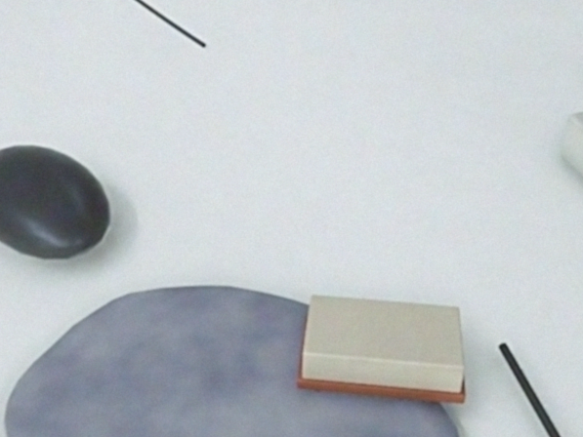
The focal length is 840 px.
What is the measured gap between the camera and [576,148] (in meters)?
0.449

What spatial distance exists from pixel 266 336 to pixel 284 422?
4.6cm

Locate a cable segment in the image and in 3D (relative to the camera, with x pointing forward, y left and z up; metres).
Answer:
(545, 417), at (0.323, -0.096, -0.076)

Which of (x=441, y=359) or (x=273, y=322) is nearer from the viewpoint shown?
(x=441, y=359)

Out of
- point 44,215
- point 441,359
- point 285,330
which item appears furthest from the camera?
point 44,215

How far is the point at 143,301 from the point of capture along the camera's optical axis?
0.371 m

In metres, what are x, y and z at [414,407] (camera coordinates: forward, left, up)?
(0.320, -0.046, -0.071)

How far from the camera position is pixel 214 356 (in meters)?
0.342

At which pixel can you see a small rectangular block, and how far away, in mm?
[403,345], 322 mm

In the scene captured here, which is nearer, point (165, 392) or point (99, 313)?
point (165, 392)

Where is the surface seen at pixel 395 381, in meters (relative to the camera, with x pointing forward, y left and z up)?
(0.321, -0.039, -0.062)

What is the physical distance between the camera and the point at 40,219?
395 millimetres

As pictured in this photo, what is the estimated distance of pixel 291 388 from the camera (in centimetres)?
32.8

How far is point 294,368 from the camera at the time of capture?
33.7 cm

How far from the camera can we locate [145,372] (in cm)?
33.7

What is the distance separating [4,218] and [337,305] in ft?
0.561

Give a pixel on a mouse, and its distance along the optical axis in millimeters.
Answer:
(59,215), 396 millimeters

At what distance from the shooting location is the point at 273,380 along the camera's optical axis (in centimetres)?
33.2

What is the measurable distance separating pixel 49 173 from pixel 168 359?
0.130m

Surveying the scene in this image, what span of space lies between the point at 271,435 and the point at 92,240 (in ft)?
0.460
